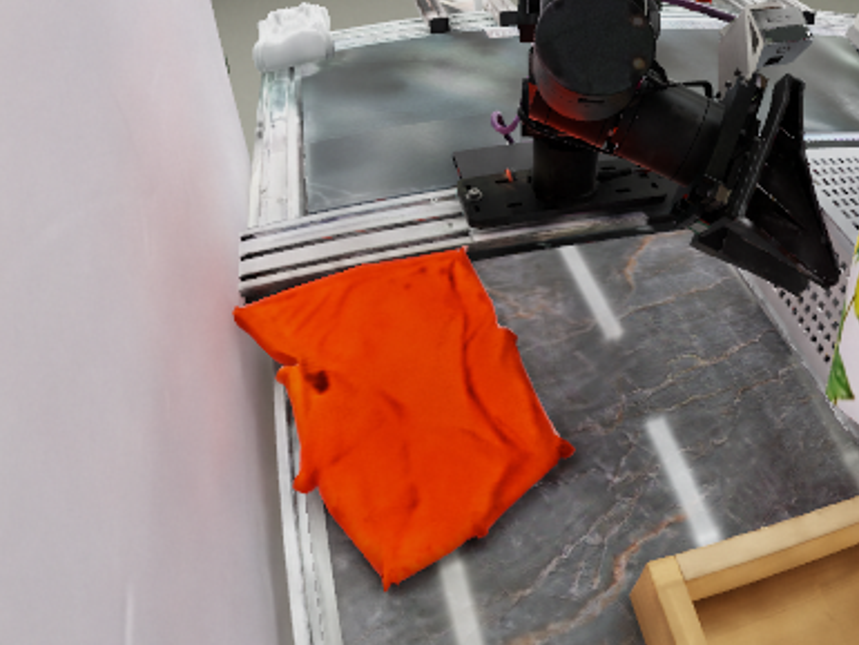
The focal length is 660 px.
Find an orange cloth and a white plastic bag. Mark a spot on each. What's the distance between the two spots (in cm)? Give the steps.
Orange cloth: at (371, 407), depth ≈ 45.1 cm
White plastic bag: at (309, 34), depth ≈ 79.4 cm
Gap across the image ≈ 54.2 cm
Depth gap = 79.4 − 45.1 = 34.3 cm
Straight-line distance = √(gap across the image² + depth gap²) = √(54.2² + 34.3²) = 64.1 cm
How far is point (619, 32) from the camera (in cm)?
26.6
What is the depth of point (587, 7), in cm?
26.4
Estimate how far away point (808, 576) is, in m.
0.379
